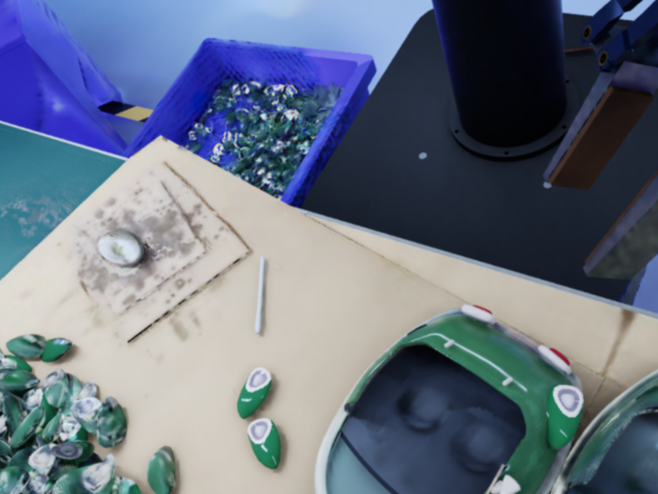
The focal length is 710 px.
Relative to the camera, the stained cardboard square at pixel (204, 222) sits at a depth of 65.9 centimeters.
The camera is separated from the green housing at pixel (478, 442) by 44.6 centimeters.
Of point (525, 7) and point (363, 143), the camera is farther from point (363, 143).
